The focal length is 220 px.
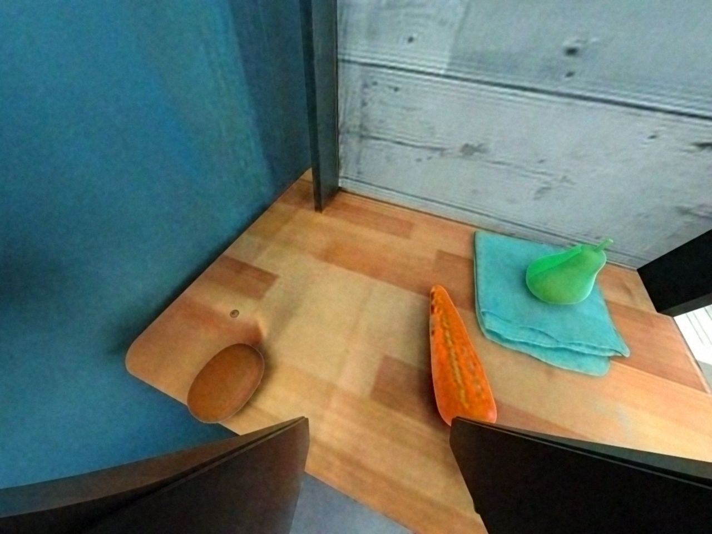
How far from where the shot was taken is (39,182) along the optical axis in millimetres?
100

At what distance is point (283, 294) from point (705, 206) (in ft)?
1.086

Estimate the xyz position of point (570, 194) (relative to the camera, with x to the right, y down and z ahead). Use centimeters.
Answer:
(18.8, -6.3, 18.9)

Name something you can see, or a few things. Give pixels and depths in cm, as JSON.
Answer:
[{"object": "green pear", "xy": [555, 281], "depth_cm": 15.9}, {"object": "orange carrot", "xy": [463, 397], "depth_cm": 11.6}]

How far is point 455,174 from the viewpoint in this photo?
213mm

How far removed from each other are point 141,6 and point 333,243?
17.8cm

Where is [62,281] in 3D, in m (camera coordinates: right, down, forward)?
(-0.162, 0.008, 0.119)

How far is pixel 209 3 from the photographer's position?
0.140m

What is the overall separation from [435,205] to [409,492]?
9.43 inches

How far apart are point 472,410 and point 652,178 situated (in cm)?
22.0

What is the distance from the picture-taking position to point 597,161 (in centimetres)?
16.7

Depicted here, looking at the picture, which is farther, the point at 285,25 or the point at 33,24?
the point at 285,25

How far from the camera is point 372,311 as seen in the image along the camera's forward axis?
176mm

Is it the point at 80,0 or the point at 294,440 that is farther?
the point at 80,0

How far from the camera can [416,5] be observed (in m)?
0.144

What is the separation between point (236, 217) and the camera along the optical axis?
8.80 inches

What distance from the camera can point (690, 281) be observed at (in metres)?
0.172

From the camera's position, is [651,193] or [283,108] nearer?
[651,193]
